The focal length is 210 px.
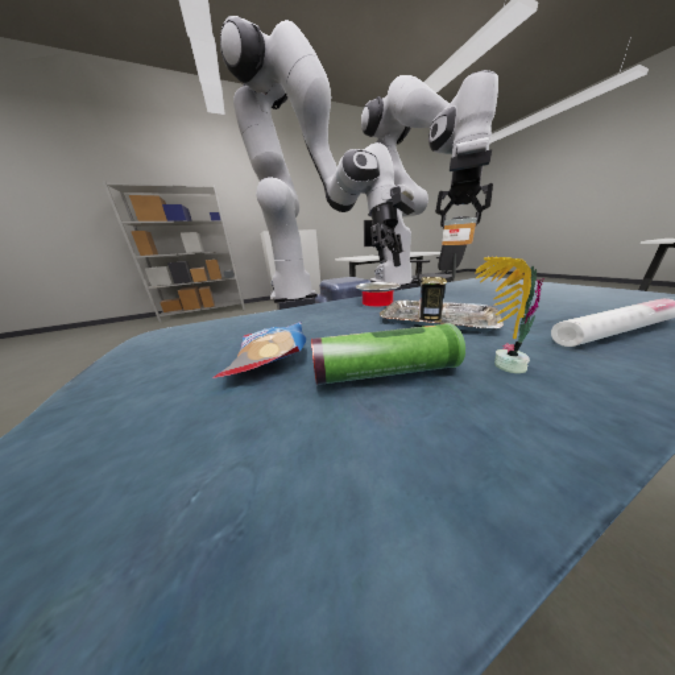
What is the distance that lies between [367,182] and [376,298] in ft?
1.06

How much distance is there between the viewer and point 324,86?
55.2cm

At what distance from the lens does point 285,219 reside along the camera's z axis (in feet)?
2.35

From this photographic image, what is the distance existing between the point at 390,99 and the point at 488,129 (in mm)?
436

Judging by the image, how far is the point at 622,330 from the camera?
375 mm

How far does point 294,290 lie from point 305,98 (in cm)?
52.0

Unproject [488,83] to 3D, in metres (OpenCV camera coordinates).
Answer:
(0.359, -0.604, 0.512)

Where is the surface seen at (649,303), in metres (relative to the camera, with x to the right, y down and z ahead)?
(0.597, -0.064, 0.411)

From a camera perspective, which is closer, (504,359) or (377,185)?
(504,359)

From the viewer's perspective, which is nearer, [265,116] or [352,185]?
[352,185]

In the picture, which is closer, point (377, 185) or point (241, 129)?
point (377, 185)

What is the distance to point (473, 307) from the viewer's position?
567 millimetres

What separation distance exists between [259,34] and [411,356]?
2.755 feet

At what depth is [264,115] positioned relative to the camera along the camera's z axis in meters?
0.65

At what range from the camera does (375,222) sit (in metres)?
0.64

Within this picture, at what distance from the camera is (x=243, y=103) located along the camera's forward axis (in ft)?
2.06

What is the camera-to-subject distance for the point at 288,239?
76.1 centimetres
